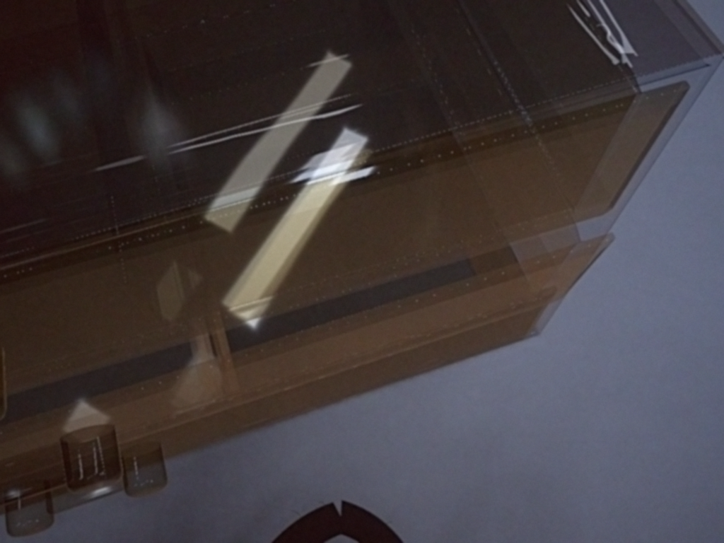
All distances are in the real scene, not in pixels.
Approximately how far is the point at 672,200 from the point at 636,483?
0.087 meters

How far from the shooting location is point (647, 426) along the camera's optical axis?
0.162 m

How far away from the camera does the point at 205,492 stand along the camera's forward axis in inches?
6.19

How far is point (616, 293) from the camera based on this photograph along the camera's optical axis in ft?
0.585

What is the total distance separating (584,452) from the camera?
15.9 cm

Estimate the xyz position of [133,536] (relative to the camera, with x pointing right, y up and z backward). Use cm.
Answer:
(-5.6, -6.5, -15.3)

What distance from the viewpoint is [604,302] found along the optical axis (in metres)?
0.177

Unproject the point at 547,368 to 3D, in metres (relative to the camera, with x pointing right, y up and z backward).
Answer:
(0.050, -0.026, -0.169)

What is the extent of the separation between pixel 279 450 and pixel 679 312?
0.116 m

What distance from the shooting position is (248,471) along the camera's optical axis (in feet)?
0.522

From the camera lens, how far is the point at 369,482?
157 mm

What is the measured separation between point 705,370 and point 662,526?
44 millimetres

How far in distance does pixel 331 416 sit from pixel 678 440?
0.089 m

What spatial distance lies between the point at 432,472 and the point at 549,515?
0.030m

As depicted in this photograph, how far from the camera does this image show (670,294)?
0.583ft

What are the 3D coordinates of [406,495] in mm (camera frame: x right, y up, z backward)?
(11, -56, -156)

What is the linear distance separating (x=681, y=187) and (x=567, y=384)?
0.076 metres

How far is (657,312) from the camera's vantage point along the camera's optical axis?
0.176 meters
